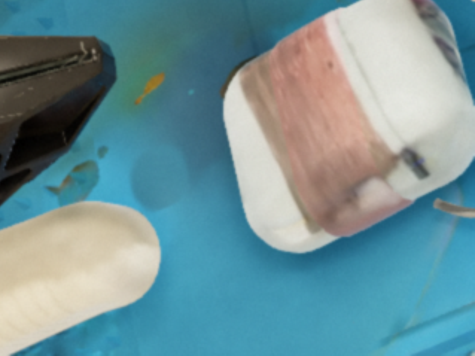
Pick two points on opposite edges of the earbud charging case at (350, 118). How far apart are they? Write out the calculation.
Physical size ≈ 5.1 cm
Opposite edges: (235, 165), (464, 74)
Apparent size = √((464 − 235)² + (165 − 74)²) = 246 px
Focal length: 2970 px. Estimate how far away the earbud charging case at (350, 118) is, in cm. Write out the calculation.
Depth = focal length × physical size ÷ apparent size = 2970 × 5.1 ÷ 246 = 61.6 cm
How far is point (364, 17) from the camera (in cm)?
60.2
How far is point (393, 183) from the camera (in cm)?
59.3
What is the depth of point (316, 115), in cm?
60.0
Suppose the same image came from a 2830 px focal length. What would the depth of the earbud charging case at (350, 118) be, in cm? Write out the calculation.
Depth = focal length × physical size ÷ apparent size = 2830 × 5.1 ÷ 246 = 58.7 cm
